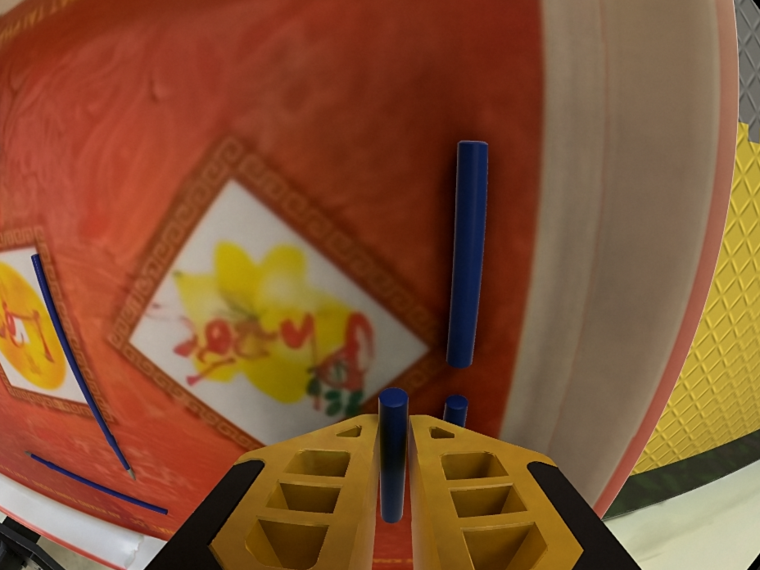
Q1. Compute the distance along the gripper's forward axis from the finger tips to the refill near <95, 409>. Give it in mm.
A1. 11

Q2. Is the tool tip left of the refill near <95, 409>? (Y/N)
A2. N

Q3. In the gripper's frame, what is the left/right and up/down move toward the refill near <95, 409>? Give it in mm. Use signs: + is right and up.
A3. (-115, -21)

